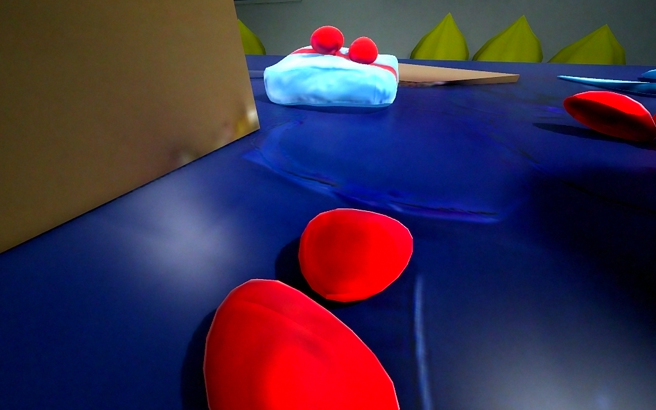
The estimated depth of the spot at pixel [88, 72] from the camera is 150 mm.
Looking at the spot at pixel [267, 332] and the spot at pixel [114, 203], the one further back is the spot at pixel [114, 203].
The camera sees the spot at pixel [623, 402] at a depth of 82 mm.
